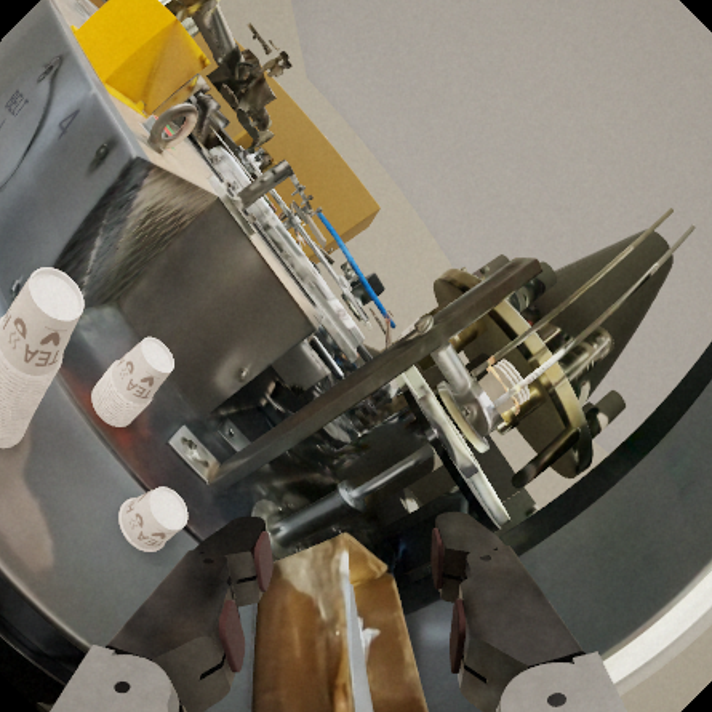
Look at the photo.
Q: What is the distance between the camera and point <556, 296>, in inches? Reply in plain English.
A: Point <556, 296> sits 19.4 in from the camera.
Q: Let me know the depth of the yellow guard box @ <165, 53>. Give it in inches. Reply in plain English.
A: Judging by eye, the yellow guard box @ <165, 53> is 6.5 in from the camera.
Q: How far back from the lens is the white cup @ <152, 519>, in inches? Reply in plain English.
A: The range from the camera to the white cup @ <152, 519> is 7.2 in.
Q: What distance separates point <260, 202> from the camera, in inches? Reply in plain English.
A: Point <260, 202> is at a depth of 16.3 in.
Q: What's the depth of point <368, 554> in this frame, in inches? Reply in plain English.
A: Along the camera's viewing axis, point <368, 554> is 11.7 in out.
